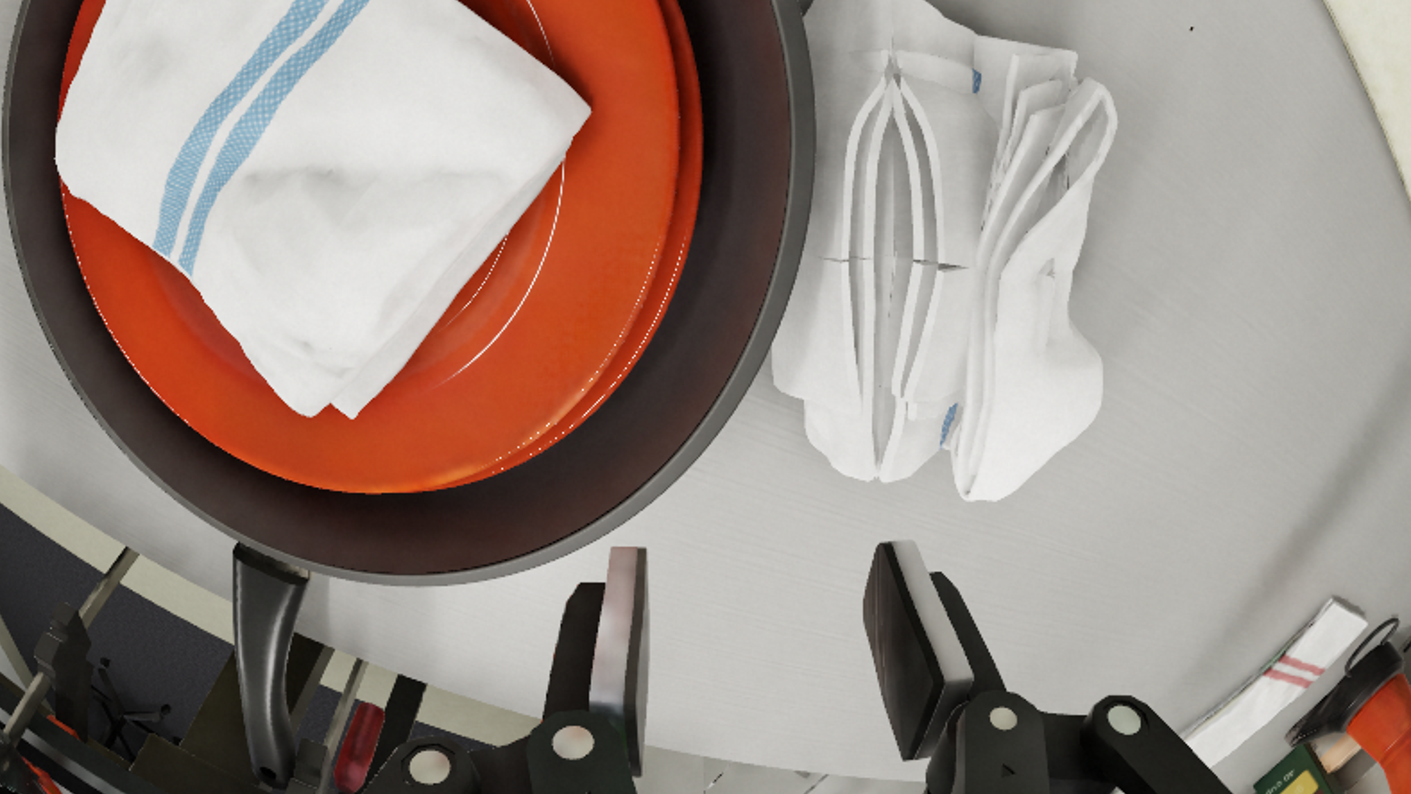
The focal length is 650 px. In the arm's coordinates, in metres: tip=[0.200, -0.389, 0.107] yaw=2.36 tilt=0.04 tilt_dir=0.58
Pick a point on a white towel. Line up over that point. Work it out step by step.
White towel: at (940, 264)
Going straight down, the gripper lands at: (735, 386)
Gap right in the image ≈ 0.060 m
Gap up in the image ≈ 0.038 m
Image right, in the arm's axes = (cos(yaw), sin(yaw)) = (cos(2.36), sin(2.36)) = (-0.710, 0.704)
Image up, in the arm's axes = (-sin(yaw), cos(yaw)) = (-0.704, -0.710)
Move = gap right × image right + gap up × image up = 0.060 × (-0.710, 0.704) + 0.038 × (-0.704, -0.710) = (-0.069, 0.015) m
Goal = tip + move = (0.200, -0.389) + (-0.069, 0.015) = (0.131, -0.374) m
Length of the move = √((-0.069)² + 0.015²) = 0.071 m
Lined up to begin with (within 0.02 m)? 0.071 ≥ 0.02, so no
